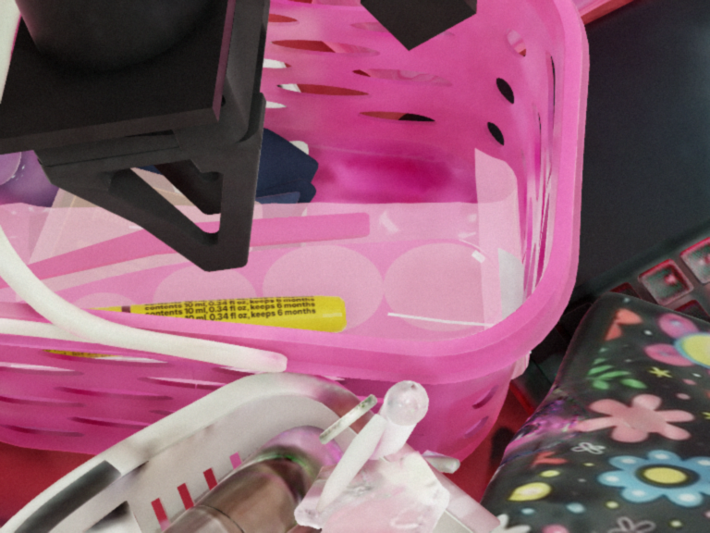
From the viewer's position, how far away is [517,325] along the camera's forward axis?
2.329 feet

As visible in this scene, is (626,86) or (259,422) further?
(626,86)

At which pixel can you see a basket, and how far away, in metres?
(41,520), 0.653 metres

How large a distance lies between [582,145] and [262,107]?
119mm

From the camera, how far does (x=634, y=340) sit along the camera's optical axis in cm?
82.5

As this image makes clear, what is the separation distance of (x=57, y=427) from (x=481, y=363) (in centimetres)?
16.8

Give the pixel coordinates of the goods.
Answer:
[379,490]

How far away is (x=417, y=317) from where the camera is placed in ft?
2.66

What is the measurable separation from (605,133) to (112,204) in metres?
0.26

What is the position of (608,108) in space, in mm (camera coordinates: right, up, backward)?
(98, 61, -907)

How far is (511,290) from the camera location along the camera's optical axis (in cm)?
78.8

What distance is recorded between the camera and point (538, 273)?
74.8 cm

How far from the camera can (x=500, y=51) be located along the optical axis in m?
0.81

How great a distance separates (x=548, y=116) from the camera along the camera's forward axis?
775 mm

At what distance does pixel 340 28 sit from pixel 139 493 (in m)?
0.21

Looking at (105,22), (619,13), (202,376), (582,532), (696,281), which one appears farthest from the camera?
(619,13)

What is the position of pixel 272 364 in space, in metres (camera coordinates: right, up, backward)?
(-0.025, -0.029, -0.709)

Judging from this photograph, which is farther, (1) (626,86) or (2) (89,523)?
(1) (626,86)

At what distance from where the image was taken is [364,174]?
2.890 ft
